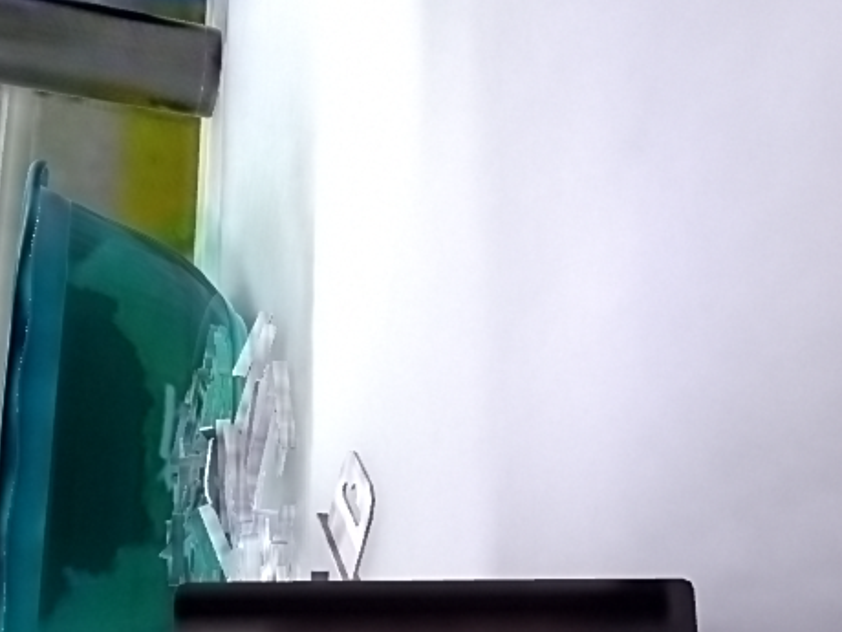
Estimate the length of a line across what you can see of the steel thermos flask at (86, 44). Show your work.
Real span ≈ 6.6 cm
Edges: (80, 97), (92, 3)
Span in pixels = sqrt((92 - 80)^2 + (97 - 3)^2) = 95 px
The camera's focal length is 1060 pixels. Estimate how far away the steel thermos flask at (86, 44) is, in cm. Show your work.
Depth = focal length * real span / span in pixels = 1060 * 6.6 / 95 = 73.6 cm
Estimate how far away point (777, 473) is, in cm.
15.5
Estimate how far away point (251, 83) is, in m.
0.65
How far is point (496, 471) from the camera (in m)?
0.25
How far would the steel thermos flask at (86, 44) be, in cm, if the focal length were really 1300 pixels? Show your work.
Depth = focal length * real span / span in pixels = 1300 * 6.6 / 95 = 90.3 cm
